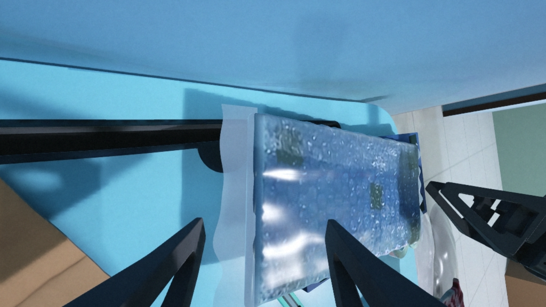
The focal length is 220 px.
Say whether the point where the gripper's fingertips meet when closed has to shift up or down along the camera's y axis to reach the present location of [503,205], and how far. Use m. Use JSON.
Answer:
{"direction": "down", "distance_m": 0.027}

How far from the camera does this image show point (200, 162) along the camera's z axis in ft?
0.532

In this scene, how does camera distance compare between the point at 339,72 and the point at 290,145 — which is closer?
the point at 290,145

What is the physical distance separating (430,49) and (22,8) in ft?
0.751

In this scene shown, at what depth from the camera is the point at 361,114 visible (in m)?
0.294

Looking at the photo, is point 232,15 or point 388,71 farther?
point 388,71

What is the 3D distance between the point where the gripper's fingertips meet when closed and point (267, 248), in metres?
0.040

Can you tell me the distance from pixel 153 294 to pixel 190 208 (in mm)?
95

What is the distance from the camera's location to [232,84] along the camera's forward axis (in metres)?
0.189

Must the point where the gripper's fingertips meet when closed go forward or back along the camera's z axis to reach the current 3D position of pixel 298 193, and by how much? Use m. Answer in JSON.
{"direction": "forward", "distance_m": 0.051}

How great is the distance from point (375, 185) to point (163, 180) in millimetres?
192

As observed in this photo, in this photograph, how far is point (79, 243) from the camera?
12.0cm

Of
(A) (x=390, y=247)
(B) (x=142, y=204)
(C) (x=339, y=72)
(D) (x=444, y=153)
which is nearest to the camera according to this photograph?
(B) (x=142, y=204)

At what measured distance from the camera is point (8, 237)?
3.64 inches

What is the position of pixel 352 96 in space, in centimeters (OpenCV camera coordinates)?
(10.3, -7.4, 28.3)

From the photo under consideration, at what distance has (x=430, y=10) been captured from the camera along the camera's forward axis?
4.47 inches

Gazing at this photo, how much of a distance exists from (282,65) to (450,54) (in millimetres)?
139

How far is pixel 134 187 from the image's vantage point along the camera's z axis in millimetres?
136

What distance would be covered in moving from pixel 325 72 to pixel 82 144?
184 millimetres

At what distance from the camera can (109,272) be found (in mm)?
126

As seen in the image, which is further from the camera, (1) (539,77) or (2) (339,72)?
(1) (539,77)

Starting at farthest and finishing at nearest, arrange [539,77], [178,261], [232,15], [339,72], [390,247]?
1. [539,77]
2. [390,247]
3. [339,72]
4. [232,15]
5. [178,261]

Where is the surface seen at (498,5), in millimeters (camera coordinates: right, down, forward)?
(119, -78, 115)

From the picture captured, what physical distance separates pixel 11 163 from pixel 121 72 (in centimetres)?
7.5

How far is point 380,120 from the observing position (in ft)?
1.057

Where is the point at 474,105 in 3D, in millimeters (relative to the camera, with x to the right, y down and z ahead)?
(1071, -256, 1156)

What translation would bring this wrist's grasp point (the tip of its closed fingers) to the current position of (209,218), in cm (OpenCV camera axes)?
(-4.4, 1.2, 5.5)
